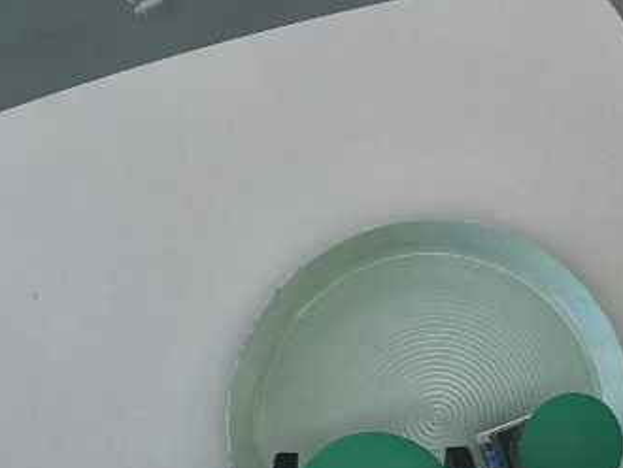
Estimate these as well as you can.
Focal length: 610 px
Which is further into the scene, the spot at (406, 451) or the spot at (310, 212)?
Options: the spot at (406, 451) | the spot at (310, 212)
the spot at (310, 212)
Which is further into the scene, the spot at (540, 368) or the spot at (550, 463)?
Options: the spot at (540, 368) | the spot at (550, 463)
the spot at (540, 368)
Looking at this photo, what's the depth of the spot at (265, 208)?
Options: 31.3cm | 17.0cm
31.3cm
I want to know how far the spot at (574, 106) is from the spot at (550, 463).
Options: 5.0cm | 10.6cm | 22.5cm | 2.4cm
22.5cm
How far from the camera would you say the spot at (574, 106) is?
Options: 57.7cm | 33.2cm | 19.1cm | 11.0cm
33.2cm
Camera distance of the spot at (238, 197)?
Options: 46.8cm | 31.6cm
31.6cm
